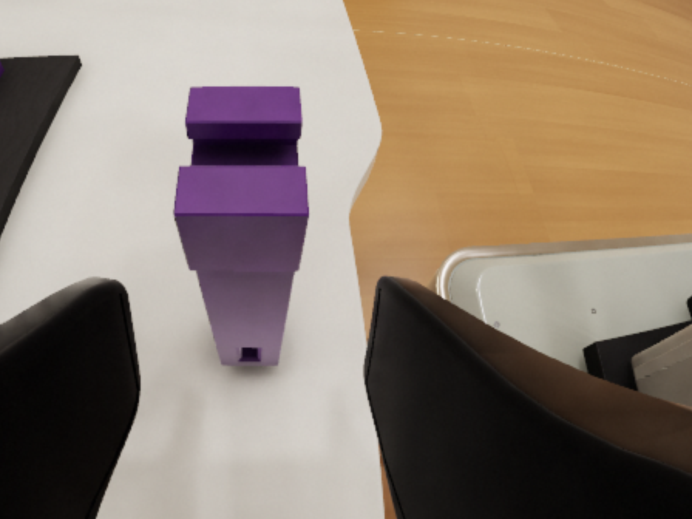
Depth reading at the purple post located at [241, 150]? Give it in centimeters. Round it. 8 centimetres
Depth reading at the spot at [465, 172]? Give it in centimeters. Round it. 121 centimetres
Depth reading at the spot at [379, 178]? Give it in centimeters. Round it. 115 centimetres
Depth reading at the spot at [212, 403]? Give it in centimeters. Round it. 15 centimetres
Depth reading at the spot at [133, 474]? Give it in centimeters. Round it. 13 centimetres
Depth reading at the spot at [501, 190]? Give it in centimeters. Round it. 120 centimetres
Which sits in front relative to the camera, the spot at [82, 468] or the spot at [96, 34]? The spot at [82, 468]
